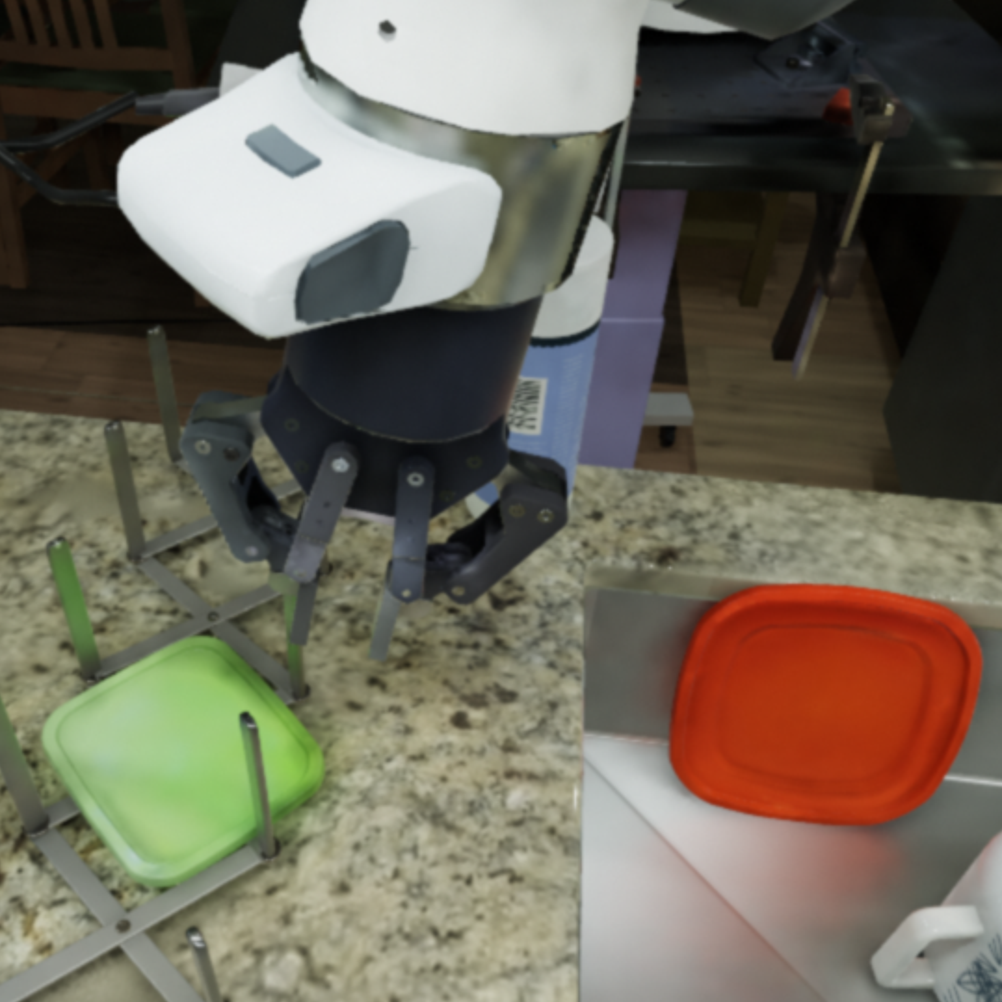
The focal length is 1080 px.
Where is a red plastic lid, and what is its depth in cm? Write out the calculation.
Location: (824, 696)
Edge pixels: (676, 682), (970, 724)
Apparent span = √((970 - 676)² + (724 - 682)²) = 297 px
True span ≈ 16.5 cm
Distance = focal length · true span / apparent span = 1080 · 16.5 / 297 = 60.0 cm
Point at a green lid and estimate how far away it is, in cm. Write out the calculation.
Location: (142, 757)
Edge pixels: (85, 819), (274, 693)
Apparent span = √((274 - 85)² + (819 - 693)²) = 227 px
True span ≈ 10.1 cm
Distance = focal length · true span / apparent span = 1080 · 10.1 / 227 = 48.1 cm
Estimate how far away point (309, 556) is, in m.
0.388
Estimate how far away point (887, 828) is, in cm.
65.5
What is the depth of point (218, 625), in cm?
55.4
